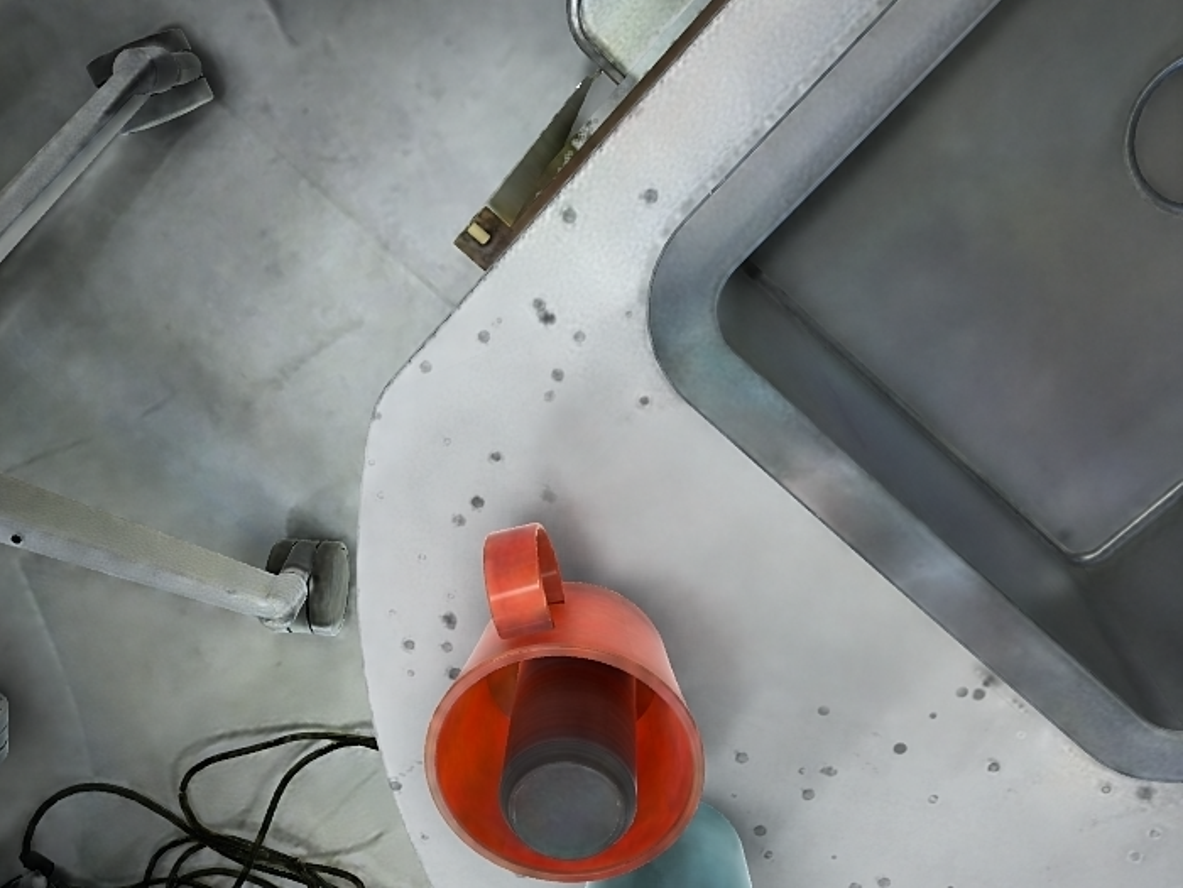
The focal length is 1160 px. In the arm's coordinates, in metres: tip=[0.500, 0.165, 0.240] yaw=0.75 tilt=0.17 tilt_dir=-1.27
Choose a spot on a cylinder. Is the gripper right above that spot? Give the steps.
Cylinder: pixel (568, 817)
Going straight down, the gripper lands at: (606, 252)
Offset right in the picture ≈ -0.004 m
Offset up in the picture ≈ -0.100 m
Picture right, in the arm's axes = (cos(yaw), sin(yaw)) = (cos(0.75), sin(0.75)) = (0.732, 0.682)
Picture up, in the arm's axes = (-sin(yaw), cos(yaw)) = (-0.682, 0.732)
Move = offset right * picture right + offset up * picture up = -0.004 * (0.732, 0.682) + (-0.100) * (-0.682, 0.732) = (0.065, -0.076) m
Goal = tip + move = (0.500, 0.165) + (0.065, -0.076) = (0.565, 0.089) m
Distance to move = sqrt(0.065^2 + (-0.076)^2) = 0.100 m
Lined up (within 0.02 m)? 0.100 >= 0.02, so no
